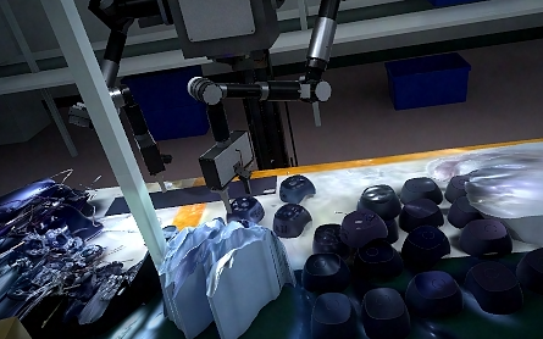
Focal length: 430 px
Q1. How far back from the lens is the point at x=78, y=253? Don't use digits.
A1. one thousand one hundred twelve millimetres

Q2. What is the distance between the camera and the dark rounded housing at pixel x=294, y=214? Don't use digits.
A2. one thousand fifty millimetres

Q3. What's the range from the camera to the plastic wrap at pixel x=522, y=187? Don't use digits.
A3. nine hundred twenty-two millimetres

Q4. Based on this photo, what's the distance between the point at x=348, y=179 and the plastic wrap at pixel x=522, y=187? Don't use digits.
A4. four hundred forty-three millimetres

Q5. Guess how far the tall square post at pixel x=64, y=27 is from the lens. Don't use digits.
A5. six hundred eighty-four millimetres

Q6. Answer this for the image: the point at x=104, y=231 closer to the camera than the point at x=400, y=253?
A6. no

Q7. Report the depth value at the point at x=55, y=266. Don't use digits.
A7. one thousand eleven millimetres

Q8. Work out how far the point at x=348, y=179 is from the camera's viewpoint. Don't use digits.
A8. one thousand two hundred thirteen millimetres

